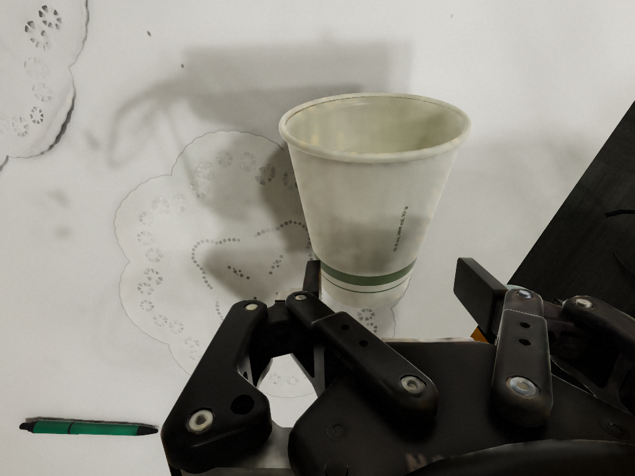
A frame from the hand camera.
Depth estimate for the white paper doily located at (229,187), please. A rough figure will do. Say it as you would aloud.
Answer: nine inches
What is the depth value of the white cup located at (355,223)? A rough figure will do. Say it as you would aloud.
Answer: five inches
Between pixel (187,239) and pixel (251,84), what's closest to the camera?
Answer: pixel (251,84)
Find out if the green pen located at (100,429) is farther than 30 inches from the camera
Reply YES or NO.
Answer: NO
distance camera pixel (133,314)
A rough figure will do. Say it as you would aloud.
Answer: eleven inches
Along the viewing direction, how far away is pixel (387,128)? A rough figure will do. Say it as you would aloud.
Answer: seven inches
